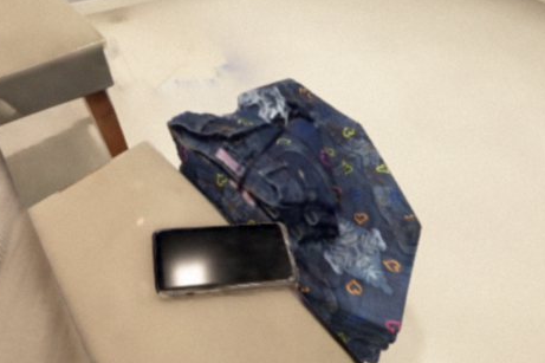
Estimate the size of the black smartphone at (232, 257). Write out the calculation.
Physical size ≈ 15.5 cm
Edge pixels: (153, 263), (292, 254)
Apparent size = √((292 − 153)² + (263 − 254)²) = 139 px
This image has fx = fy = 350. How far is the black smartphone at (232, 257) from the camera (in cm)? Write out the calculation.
Distance from the camera = focal length × physical size ÷ apparent size = 350 × 15.5 ÷ 139 = 39.0 cm
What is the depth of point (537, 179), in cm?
112.5
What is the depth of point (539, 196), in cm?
107.9
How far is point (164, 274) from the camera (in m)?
0.378
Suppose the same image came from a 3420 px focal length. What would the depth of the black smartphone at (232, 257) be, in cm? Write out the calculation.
Distance from the camera = focal length × physical size ÷ apparent size = 3420 × 15.5 ÷ 139 = 381.4 cm
